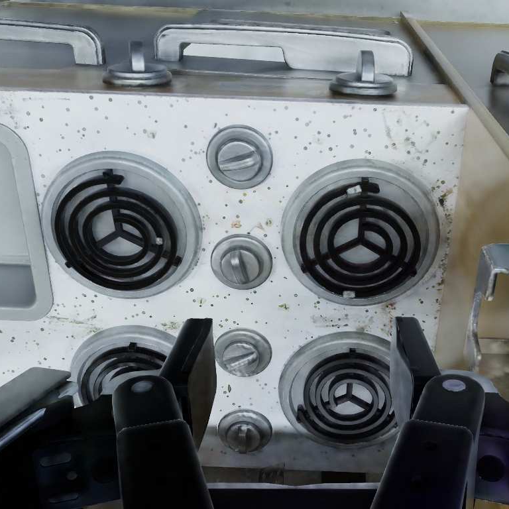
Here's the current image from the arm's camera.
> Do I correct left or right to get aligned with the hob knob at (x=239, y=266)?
Left!
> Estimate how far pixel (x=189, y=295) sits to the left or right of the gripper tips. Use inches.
Around 4.3 inches left.
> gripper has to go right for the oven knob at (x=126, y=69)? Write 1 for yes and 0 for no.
0
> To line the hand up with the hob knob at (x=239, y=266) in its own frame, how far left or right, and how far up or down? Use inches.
Go 2.4 inches left and 3.7 inches down.
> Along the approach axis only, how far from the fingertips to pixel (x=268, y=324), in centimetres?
About 39.7 centimetres.
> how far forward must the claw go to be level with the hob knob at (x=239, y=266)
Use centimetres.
Approximately 36.4 centimetres.
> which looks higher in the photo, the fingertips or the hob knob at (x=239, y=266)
The hob knob at (x=239, y=266) is higher in the photo.
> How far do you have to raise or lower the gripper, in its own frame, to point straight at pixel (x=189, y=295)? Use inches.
The up/down offset of pixel (x=189, y=295) from the tool axis, in the gripper frame, is 5.1 inches down.
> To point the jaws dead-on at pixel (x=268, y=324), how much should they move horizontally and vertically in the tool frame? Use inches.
Move the gripper 1.6 inches left and 6.3 inches down.
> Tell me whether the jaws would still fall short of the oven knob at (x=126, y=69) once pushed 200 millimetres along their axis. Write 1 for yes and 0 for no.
1
